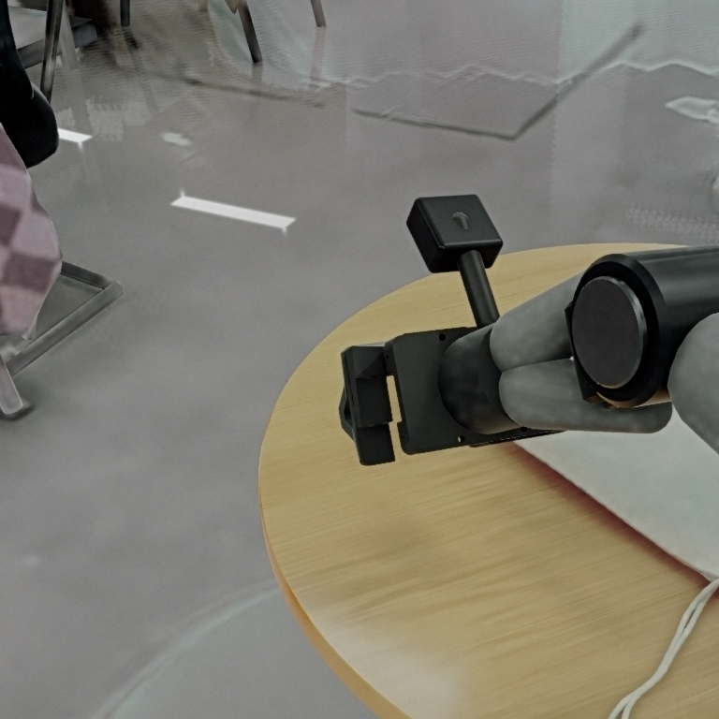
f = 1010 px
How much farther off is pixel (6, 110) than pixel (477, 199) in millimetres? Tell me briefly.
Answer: Around 1393 millimetres deeper.
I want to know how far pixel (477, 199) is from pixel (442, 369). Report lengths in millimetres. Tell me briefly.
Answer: Roughly 104 millimetres.
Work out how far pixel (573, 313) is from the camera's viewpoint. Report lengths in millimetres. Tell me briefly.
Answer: 433 millimetres, roughly.
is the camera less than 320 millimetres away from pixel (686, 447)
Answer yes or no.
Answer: no
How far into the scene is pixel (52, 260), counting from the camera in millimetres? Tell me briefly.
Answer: It's 1851 millimetres away.
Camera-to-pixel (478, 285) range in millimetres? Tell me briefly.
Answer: It's roughly 551 millimetres from the lens.
